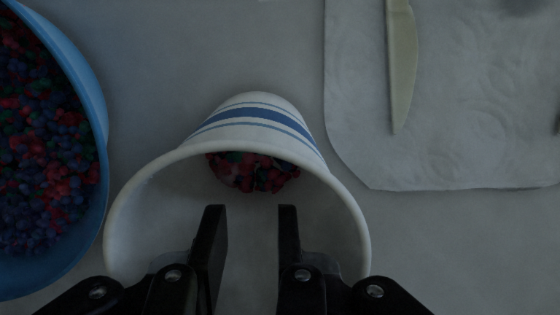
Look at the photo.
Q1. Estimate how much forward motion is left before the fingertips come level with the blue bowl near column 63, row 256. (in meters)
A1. About 0.035 meters.

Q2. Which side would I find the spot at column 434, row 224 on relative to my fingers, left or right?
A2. Right.

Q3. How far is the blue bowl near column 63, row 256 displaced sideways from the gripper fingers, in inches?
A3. Left: 4.0 inches.

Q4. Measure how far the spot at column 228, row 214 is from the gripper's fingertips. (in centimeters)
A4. About 6.2 centimeters.

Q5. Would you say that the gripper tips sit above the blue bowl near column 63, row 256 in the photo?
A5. Yes.

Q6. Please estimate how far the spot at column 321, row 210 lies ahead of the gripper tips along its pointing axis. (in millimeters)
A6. About 27 millimeters.

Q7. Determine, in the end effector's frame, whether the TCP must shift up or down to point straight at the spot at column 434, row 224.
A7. Down.

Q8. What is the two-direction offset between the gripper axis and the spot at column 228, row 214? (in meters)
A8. Left: 0.017 meters, down: 0.029 meters.

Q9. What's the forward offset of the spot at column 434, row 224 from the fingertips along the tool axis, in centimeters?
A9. About 8.7 centimeters.

